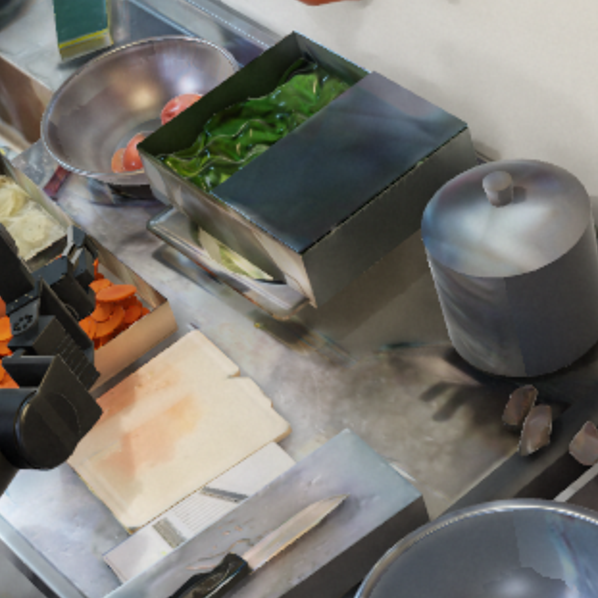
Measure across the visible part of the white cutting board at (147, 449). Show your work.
Actual span ≈ 21.3 cm
Edge pixels: (92, 490), (247, 377)
Apparent span = √((247 - 92)² + (490 - 377)²) = 192 px
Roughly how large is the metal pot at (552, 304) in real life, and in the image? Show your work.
Actual span ≈ 22.6 cm
Edge pixels: (495, 161), (534, 375)
Apparent span = √((534 - 495)² + (375 - 161)²) = 218 px
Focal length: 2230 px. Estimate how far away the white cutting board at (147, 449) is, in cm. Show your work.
Distance from the camera = focal length · actual span / apparent span = 2230 · 21.3 / 192 = 247.4 cm
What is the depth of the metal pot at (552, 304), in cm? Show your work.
Distance from the camera = focal length · actual span / apparent span = 2230 · 22.6 / 218 = 231.2 cm
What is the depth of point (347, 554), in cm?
217.4
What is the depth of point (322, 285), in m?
2.39
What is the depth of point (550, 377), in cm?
232.9
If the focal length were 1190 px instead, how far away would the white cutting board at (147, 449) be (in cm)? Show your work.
Distance from the camera = focal length · actual span / apparent span = 1190 · 21.3 / 192 = 132.0 cm
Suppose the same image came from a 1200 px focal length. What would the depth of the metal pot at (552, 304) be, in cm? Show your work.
Distance from the camera = focal length · actual span / apparent span = 1200 · 22.6 / 218 = 124.4 cm
